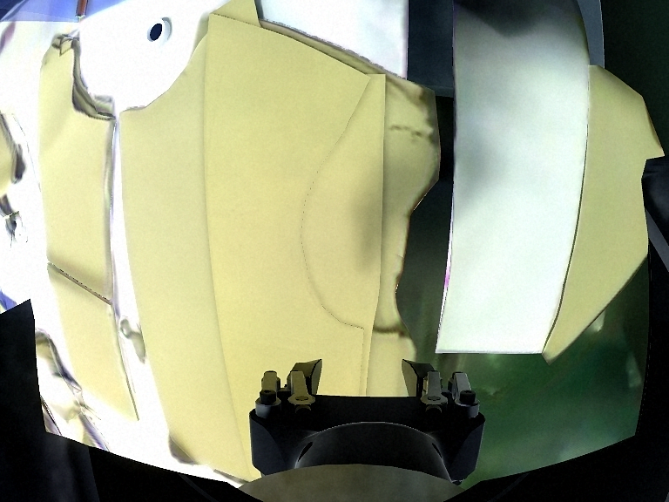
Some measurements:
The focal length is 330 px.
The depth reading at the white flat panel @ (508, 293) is 15.3 inches.
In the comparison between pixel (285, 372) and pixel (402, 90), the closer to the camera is pixel (402, 90).
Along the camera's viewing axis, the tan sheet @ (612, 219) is 13.0 inches out.
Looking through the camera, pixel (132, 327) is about 16.8 inches away.
